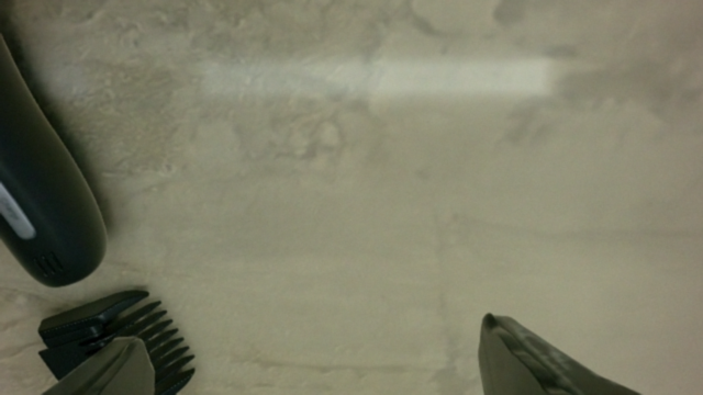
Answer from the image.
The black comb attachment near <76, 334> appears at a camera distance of 289 mm.
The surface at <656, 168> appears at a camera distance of 286 mm.
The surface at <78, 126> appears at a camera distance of 263 mm.
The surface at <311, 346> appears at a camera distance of 313 mm.
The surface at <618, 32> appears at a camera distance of 261 mm.
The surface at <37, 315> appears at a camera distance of 297 mm.
